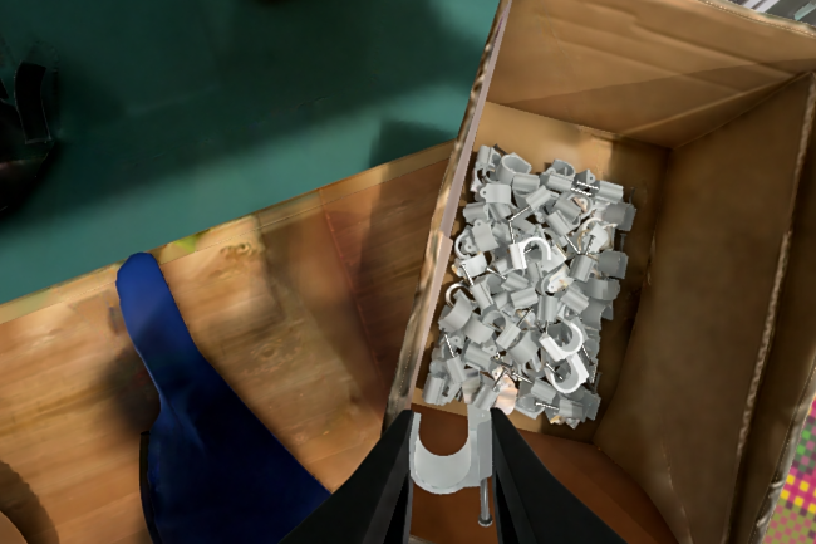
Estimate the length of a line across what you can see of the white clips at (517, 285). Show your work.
Actual span ≈ 10.4 cm
Opposite edges: (453, 271), (612, 306)
Span in pixels = sqrt((612 - 453)^2 + (306 - 271)^2) = 163 px
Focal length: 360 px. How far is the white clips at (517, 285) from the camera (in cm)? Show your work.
Depth = focal length * actual span / span in pixels = 360 * 10.4 / 163 = 23.0 cm
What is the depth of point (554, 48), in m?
0.184
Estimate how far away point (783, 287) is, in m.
0.149
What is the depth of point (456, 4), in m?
0.382
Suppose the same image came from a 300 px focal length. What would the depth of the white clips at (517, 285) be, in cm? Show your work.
Depth = focal length * actual span / span in pixels = 300 * 10.4 / 163 = 19.1 cm
